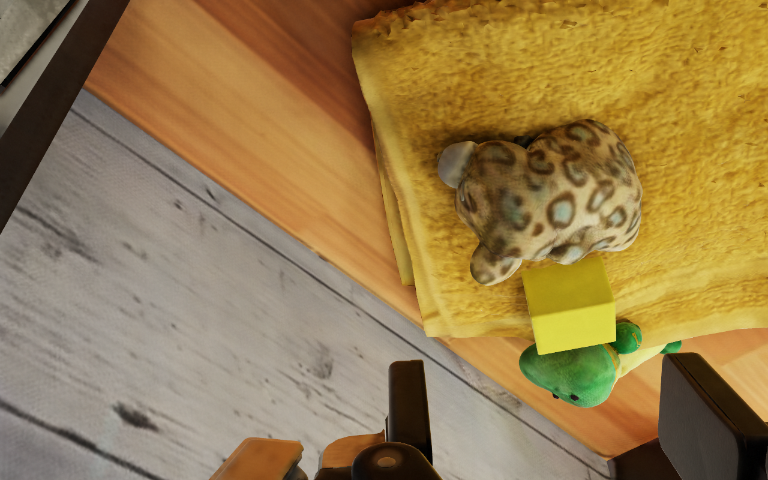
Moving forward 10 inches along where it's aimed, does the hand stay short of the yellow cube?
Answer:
Nope.
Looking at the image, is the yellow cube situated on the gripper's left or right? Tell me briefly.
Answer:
That's right.
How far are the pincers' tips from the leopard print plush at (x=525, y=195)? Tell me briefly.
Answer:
The gap is 3.0 inches.
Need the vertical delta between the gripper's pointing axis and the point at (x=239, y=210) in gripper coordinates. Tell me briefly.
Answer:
Target offset 0.4 inches up.
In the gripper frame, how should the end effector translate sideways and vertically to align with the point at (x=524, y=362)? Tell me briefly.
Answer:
Go 0.8 inches right and 2.2 inches down.
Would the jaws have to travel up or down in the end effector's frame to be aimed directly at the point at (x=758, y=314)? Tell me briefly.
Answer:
It's down.
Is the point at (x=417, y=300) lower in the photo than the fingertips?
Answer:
Nope.
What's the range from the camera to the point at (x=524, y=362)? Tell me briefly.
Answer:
Roughly 12.2 inches.
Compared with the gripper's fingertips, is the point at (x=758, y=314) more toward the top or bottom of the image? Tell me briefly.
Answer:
The point at (x=758, y=314) is closer to the top edge than the gripper's fingertips.
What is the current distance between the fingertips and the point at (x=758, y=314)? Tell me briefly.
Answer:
7.1 inches away.
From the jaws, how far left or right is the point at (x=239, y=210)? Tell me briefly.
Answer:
3.5 inches left or so.
